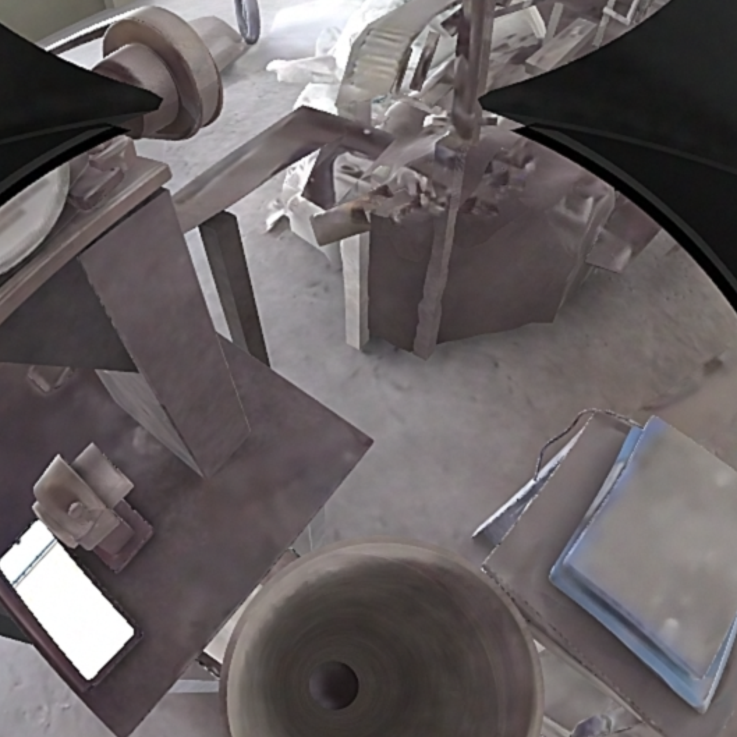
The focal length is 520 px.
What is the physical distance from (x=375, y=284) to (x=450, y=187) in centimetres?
41.0

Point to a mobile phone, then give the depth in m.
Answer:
(52, 585), 0.391 m

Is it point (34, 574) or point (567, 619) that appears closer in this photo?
point (34, 574)

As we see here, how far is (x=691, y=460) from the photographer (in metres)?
0.491

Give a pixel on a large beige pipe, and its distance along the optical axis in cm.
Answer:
[438,687], 27.1 cm

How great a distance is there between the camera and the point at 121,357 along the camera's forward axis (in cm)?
31.1

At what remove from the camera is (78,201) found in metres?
0.230

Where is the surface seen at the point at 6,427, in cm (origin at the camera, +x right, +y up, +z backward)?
(-40.6, -5.5, -48.3)

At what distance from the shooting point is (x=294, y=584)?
179 millimetres

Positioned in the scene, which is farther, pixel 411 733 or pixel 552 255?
pixel 552 255

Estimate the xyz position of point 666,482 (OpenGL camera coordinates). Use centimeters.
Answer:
(31.5, -10.9, -47.6)

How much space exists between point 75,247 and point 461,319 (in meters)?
1.363

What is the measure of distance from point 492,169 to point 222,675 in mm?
1287

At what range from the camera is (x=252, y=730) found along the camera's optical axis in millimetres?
165

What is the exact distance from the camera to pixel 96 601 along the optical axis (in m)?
0.389

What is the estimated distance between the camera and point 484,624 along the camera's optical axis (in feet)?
0.610

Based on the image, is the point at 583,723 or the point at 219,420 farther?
the point at 583,723

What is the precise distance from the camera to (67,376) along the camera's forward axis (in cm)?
51.9

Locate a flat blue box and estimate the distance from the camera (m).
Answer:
(661, 564), 0.417 m

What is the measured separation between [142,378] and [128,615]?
0.229m

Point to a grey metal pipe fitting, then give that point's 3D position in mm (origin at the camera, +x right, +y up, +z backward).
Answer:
[78, 516], at (-205, -101, -317)
